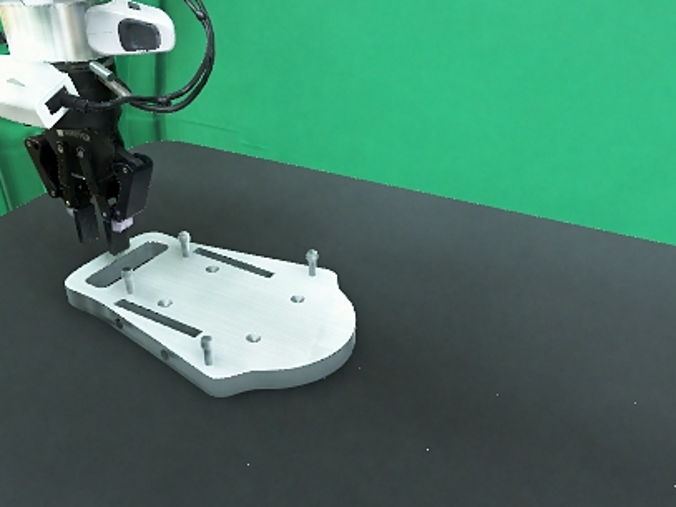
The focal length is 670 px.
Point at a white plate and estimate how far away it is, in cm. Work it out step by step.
Pixel: (181, 305)
Endpoints: (68, 295), (355, 336)
Apparent span = sqrt((355 - 68)**2 + (336 - 295)**2) = 290 px
Physical span ~ 27.4 cm
Depth = focal length * physical span / apparent span = 670 * 27.4 / 290 = 63.3 cm
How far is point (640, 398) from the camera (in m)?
0.546
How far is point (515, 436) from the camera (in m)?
0.509
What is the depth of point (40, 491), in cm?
45.9
